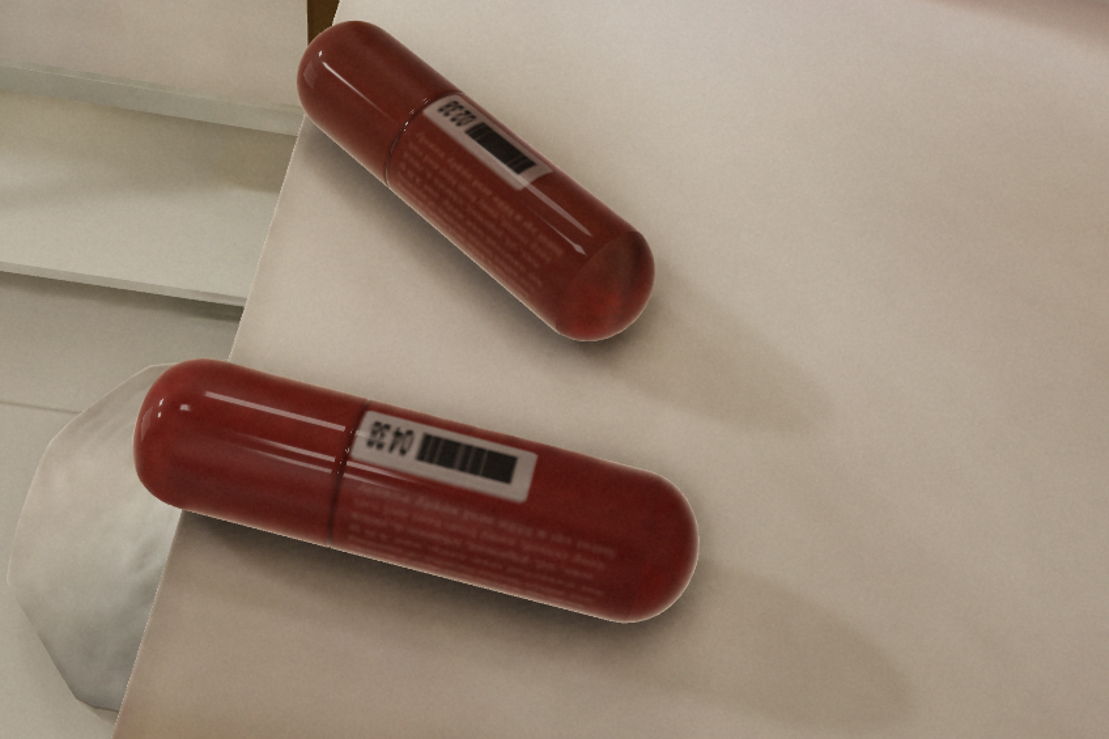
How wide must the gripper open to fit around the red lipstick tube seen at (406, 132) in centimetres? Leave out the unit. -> 2.1
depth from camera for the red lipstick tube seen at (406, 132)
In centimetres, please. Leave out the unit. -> 19.9
